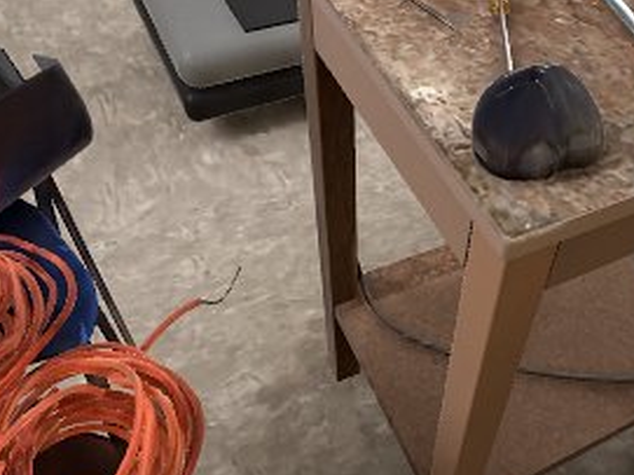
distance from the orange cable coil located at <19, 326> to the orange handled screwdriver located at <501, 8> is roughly 0.385 m
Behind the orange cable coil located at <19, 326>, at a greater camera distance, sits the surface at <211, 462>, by 0.534 m.
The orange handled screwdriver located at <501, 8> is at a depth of 0.476 m.
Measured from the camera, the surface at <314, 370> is 1.054 m away.
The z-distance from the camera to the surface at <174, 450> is 0.395 m.
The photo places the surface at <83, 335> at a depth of 0.506 m.
